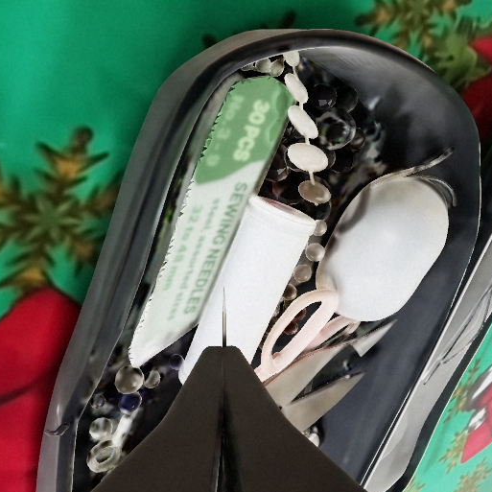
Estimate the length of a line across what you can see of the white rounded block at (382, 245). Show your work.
Actual size ≈ 5.0 cm
Opposite edges: (337, 314), (429, 176)
Apparent size = sqrt((429 - 337)^2 + (314 - 176)^2) = 166 px
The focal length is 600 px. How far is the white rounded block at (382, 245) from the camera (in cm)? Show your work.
Distance = focal length * actual size / apparent size = 600 * 5.0 / 166 = 18.1 cm
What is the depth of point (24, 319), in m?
0.150
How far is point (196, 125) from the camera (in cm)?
15.2
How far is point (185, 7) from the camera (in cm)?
13.9
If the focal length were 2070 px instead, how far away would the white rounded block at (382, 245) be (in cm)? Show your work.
Distance = focal length * actual size / apparent size = 2070 * 5.0 / 166 = 62.3 cm
